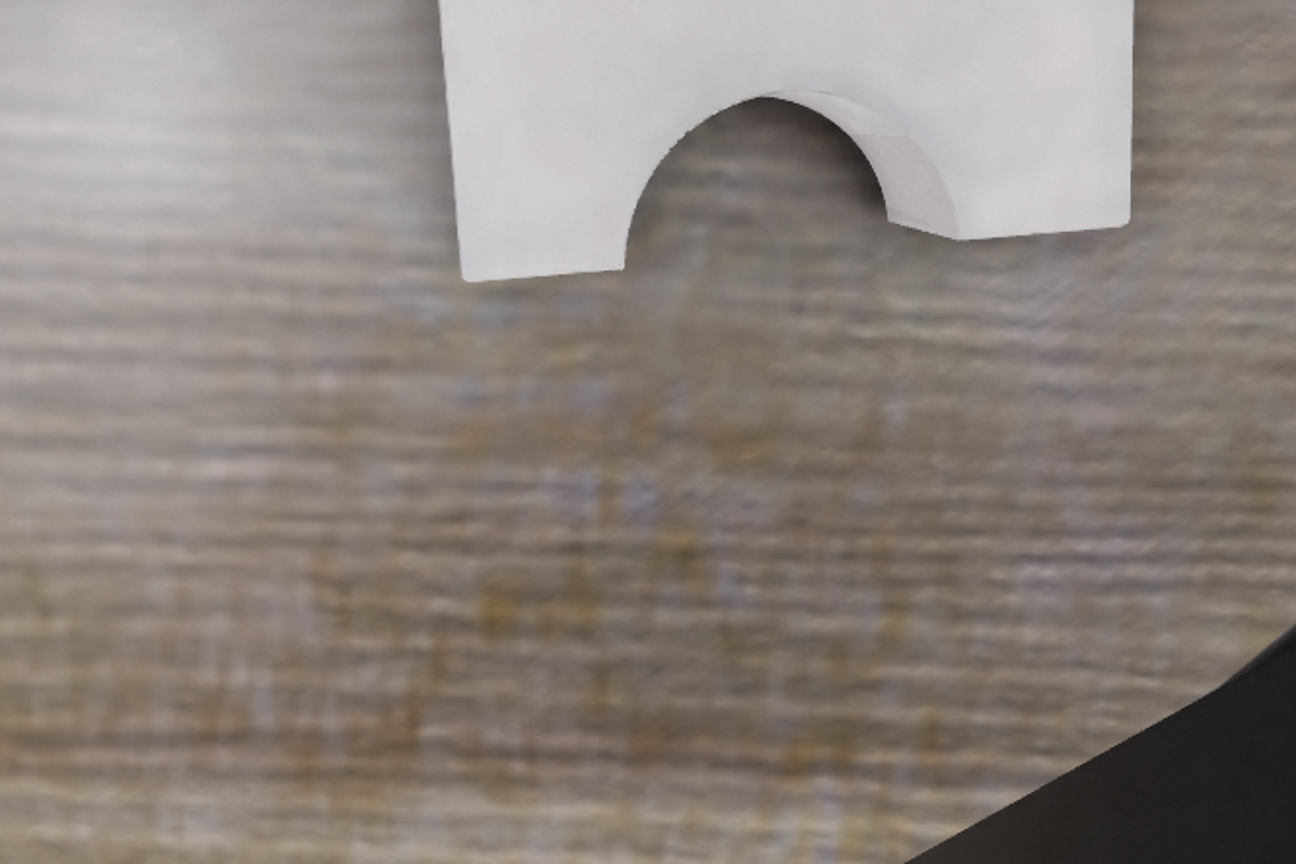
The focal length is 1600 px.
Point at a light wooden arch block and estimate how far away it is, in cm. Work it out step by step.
Position in the image: (573, 135)
Edges: (447, 112), (1132, 54)
Span in pixels = √((1132 - 447)² + (112 - 54)²) = 687 px
Real span ≈ 6.1 cm
Depth = focal length · real span / span in pixels = 1600 · 6.1 / 687 = 14.2 cm
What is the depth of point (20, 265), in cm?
17.6
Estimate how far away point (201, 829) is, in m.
0.193
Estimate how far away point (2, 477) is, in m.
0.182
